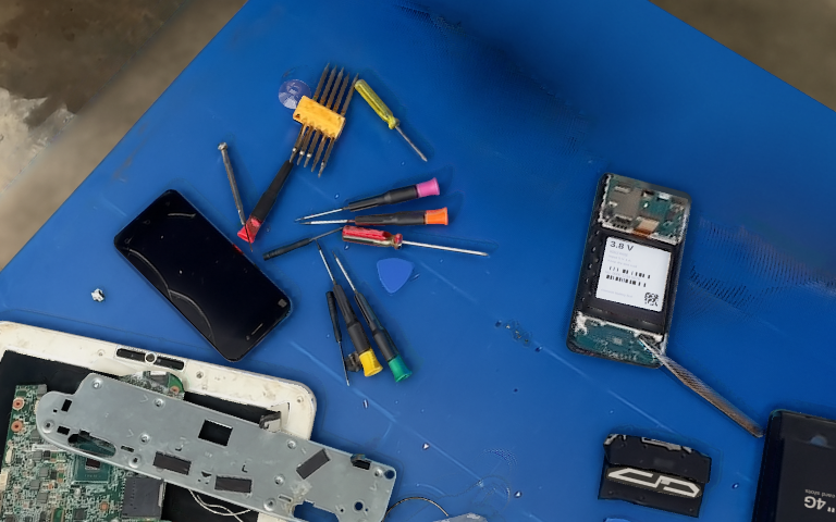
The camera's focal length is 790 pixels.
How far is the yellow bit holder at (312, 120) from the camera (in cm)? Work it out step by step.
True size: about 4.4 cm
Opposite edges: (297, 105), (343, 127)
Size in the image = sqrt((343 - 297)^2 + (127 - 105)^2) = 51 px
Distance from the camera = focal length * true size / size in the image = 790 * 4.4 / 51 = 68.2 cm
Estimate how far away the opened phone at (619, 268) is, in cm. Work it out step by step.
True size: about 8.1 cm
Opposite edges: (582, 261), (678, 279)
Size in the image = sqrt((678 - 582)^2 + (279 - 261)^2) = 98 px
Distance from the camera = focal length * true size / size in the image = 790 * 8.1 / 98 = 65.3 cm
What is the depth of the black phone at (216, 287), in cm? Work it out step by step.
True size: about 15.1 cm
Opposite edges: (141, 212), (266, 337)
Size in the image = sqrt((266 - 141)^2 + (337 - 212)^2) = 177 px
Distance from the camera = focal length * true size / size in the image = 790 * 15.1 / 177 = 67.4 cm
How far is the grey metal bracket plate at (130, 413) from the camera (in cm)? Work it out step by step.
True size: about 27.2 cm
Opposite edges: (39, 401), (387, 506)
Size in the image = sqrt((387 - 39)^2 + (506 - 401)^2) = 363 px
Distance from the camera = focal length * true size / size in the image = 790 * 27.2 / 363 = 59.2 cm
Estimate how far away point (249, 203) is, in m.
0.672
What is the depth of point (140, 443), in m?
0.586
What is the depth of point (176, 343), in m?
0.634
